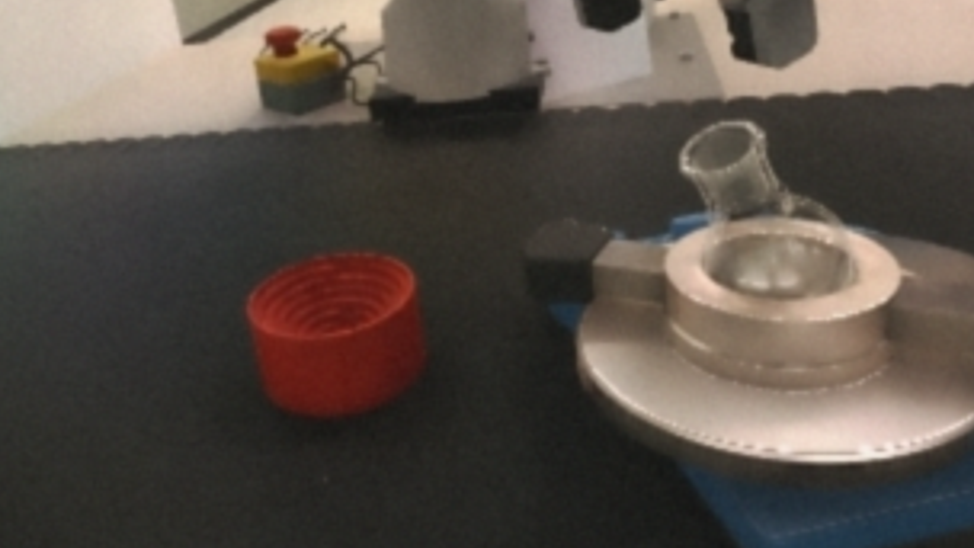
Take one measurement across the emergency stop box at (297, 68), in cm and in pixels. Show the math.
Real span ≈ 10.2 cm
Opposite edges: (289, 26), (307, 115)
Apparent span = sqrt((307 - 289)^2 + (115 - 26)^2) = 91 px
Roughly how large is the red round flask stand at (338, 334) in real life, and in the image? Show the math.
Real span ≈ 9.0 cm
Opposite edges: (256, 351), (419, 318)
Apparent span = sqrt((419 - 256)^2 + (351 - 318)^2) = 166 px
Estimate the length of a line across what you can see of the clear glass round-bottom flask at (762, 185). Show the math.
Real span ≈ 6.0 cm
Opposite edges: (749, 121), (786, 300)
Apparent span = sqrt((786 - 749)^2 + (300 - 121)^2) = 183 px
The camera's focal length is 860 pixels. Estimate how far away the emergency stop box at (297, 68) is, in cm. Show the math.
Depth = focal length * real span / apparent span = 860 * 10.2 / 91 = 96.4 cm
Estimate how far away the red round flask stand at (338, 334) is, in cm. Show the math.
Depth = focal length * real span / apparent span = 860 * 9.0 / 166 = 46.6 cm
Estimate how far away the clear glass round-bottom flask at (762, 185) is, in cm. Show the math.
Depth = focal length * real span / apparent span = 860 * 6.0 / 183 = 28.2 cm
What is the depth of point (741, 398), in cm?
28.4
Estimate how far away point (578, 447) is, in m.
0.41
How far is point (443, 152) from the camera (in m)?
0.82
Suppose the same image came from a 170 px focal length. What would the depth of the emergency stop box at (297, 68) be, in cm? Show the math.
Depth = focal length * real span / apparent span = 170 * 10.2 / 91 = 19.1 cm
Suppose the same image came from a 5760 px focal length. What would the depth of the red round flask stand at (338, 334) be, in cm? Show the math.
Depth = focal length * real span / apparent span = 5760 * 9.0 / 166 = 312.3 cm
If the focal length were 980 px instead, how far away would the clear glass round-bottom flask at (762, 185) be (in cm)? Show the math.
Depth = focal length * real span / apparent span = 980 * 6.0 / 183 = 32.1 cm
